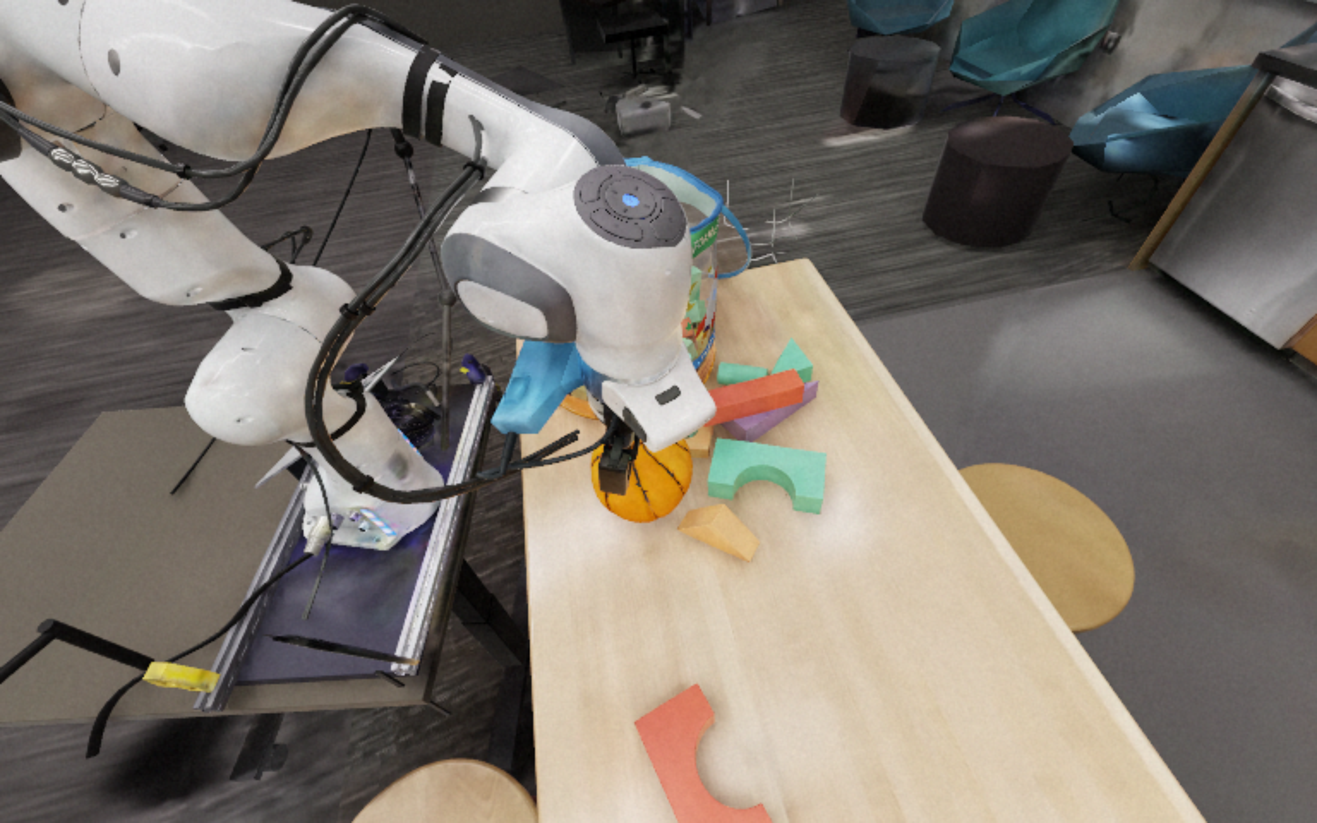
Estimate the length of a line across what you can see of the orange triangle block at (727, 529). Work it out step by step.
Physical size ≈ 10.2 cm
Edge pixels: (687, 511), (759, 543)
Size in pixels = √((759 − 687)² + (543 − 511)²) = 79 px
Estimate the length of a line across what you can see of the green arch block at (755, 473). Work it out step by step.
Physical size ≈ 15.1 cm
Edge pixels: (710, 467), (824, 483)
Size in pixels = √((824 − 710)² + (483 − 467)²) = 115 px
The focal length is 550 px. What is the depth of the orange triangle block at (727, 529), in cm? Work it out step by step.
Distance = focal length × physical size ÷ size in pixels = 550 × 10.2 ÷ 79 = 71.0 cm
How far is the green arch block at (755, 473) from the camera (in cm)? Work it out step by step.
Distance = focal length × physical size ÷ size in pixels = 550 × 15.1 ÷ 115 = 72.2 cm
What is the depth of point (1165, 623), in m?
1.50
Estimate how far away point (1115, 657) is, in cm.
145.3
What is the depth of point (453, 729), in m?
1.47
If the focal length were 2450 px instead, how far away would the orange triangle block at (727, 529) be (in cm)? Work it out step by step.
Distance = focal length × physical size ÷ size in pixels = 2450 × 10.2 ÷ 79 = 316.3 cm
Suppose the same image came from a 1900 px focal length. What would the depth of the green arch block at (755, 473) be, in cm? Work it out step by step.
Distance = focal length × physical size ÷ size in pixels = 1900 × 15.1 ÷ 115 = 249.5 cm
